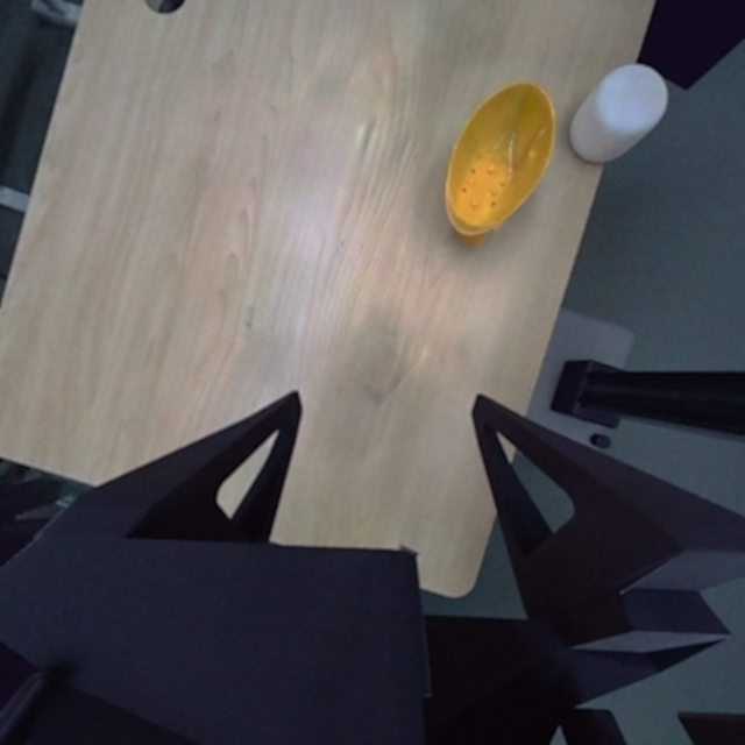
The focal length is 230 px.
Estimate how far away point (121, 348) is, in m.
0.257
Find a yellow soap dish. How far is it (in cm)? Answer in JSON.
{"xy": [481, 187], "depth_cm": 22.6}
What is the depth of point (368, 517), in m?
0.253
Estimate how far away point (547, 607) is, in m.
0.069
